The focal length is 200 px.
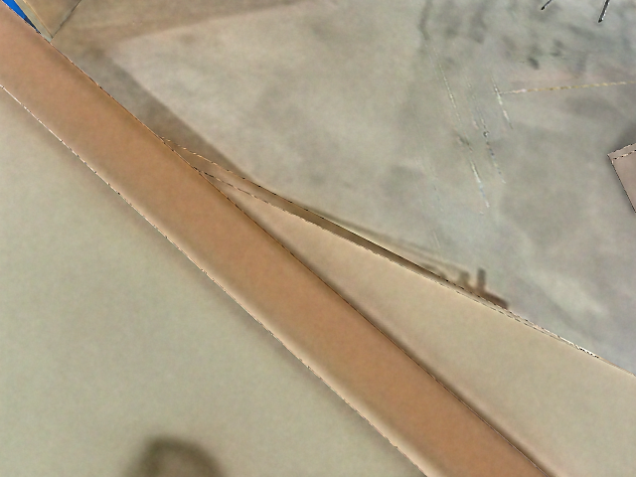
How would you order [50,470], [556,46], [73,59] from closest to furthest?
[50,470]
[73,59]
[556,46]

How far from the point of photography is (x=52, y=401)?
0.070m

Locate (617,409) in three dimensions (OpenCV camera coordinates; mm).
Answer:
(125, 72, 85)

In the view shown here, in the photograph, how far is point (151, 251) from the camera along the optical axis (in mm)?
82

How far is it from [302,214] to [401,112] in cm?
17.5

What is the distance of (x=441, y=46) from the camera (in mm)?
225

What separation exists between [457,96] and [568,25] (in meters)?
0.201

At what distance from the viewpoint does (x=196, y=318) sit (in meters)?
0.079

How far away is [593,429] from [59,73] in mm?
260

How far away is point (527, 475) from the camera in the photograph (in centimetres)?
6.8

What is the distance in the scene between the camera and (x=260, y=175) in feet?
0.581

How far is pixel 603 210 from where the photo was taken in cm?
20.0

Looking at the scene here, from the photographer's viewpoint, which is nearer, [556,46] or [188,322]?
[188,322]

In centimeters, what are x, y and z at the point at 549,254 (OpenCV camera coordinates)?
(21.0, 1.5, 18.6)

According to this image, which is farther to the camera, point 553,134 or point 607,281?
point 553,134

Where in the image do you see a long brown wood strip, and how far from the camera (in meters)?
[426, 427], 0.068 meters

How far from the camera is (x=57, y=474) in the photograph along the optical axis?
0.066 metres

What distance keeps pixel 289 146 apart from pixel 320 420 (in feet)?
0.617
